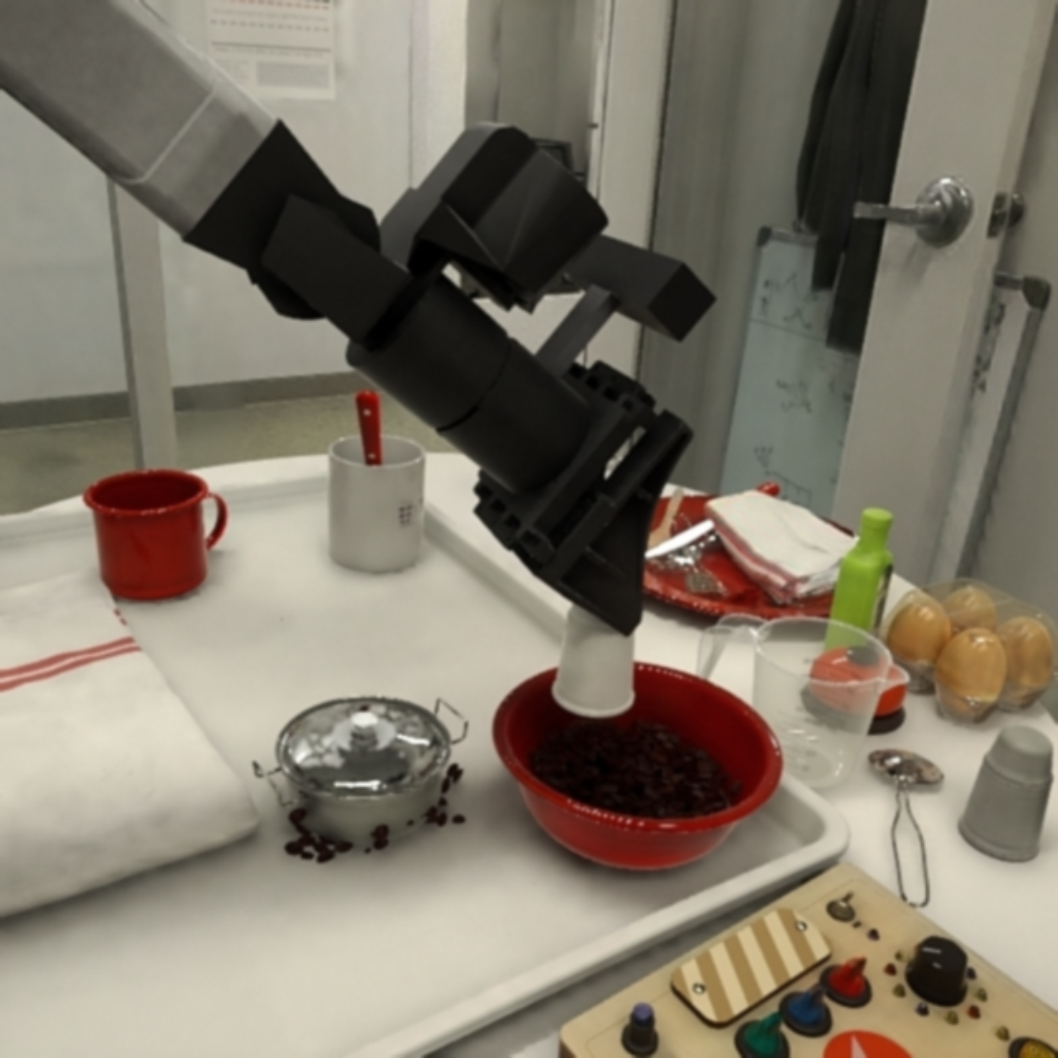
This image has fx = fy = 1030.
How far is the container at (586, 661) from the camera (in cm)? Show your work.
Physical span ≈ 4.0 cm
Edge pixels: (560, 656), (632, 670)
Span in pixels = √((632 - 560)² + (670 - 656)²) = 73 px
Distance = focal length · physical span / span in pixels = 1030 · 4.0 / 73 = 56.4 cm
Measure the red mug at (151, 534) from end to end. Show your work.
Physical span ≈ 11.3 cm
Edge pixels: (96, 546), (227, 518)
Span in pixels = √((227 - 96)² + (546 - 518)²) = 134 px
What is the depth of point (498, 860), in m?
0.560
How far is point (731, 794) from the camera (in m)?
0.588
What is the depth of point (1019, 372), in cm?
150.9
